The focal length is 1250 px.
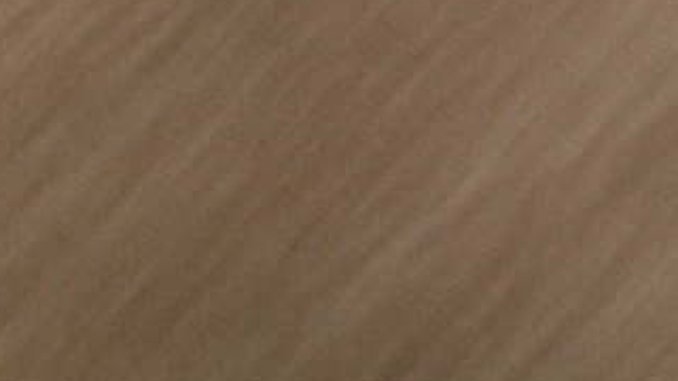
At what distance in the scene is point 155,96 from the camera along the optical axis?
0.682 ft

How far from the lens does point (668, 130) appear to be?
0.202 metres

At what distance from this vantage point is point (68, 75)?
20.9cm

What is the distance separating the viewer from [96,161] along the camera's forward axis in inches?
8.12

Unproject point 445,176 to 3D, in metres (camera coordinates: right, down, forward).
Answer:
(0.017, -0.002, 0.202)

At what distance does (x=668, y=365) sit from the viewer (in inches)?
7.65

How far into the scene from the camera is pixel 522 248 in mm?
199

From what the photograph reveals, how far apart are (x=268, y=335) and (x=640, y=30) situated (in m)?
0.079

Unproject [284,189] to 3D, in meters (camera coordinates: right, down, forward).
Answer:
(-0.009, 0.000, 0.203)

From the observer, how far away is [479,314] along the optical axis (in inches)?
7.78

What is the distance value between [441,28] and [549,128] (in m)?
0.025

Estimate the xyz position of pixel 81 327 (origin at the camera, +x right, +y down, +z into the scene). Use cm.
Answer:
(-4.1, 2.2, 20.1)

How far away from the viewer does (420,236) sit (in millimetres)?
201

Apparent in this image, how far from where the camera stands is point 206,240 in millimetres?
203
